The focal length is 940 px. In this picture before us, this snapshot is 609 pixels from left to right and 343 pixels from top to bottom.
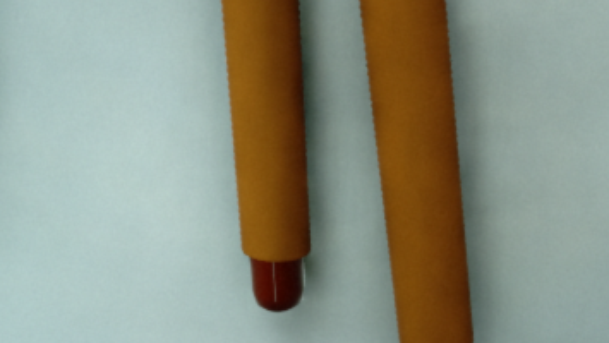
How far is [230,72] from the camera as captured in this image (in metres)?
0.113

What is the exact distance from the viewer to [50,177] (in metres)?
0.128

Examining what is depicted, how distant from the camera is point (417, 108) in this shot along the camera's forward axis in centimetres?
11.1

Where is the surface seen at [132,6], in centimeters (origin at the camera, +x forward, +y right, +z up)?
(11.8, -2.1, 2.0)

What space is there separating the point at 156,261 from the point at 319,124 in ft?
0.101

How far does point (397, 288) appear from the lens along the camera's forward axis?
124mm

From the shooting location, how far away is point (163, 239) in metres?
0.130

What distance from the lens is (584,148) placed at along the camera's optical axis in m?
0.121

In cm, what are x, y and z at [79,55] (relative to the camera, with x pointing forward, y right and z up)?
(12.1, -2.8, 1.5)

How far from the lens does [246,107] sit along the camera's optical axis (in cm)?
11.4

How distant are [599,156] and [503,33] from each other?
21 millimetres

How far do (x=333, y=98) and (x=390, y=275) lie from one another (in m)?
0.027

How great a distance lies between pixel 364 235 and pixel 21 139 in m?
0.047

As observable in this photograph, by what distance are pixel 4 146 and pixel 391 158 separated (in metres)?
0.052

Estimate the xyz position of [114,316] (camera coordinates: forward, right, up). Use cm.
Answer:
(13.6, -2.7, -2.1)

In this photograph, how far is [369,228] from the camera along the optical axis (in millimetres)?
127

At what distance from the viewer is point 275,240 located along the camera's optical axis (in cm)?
12.0
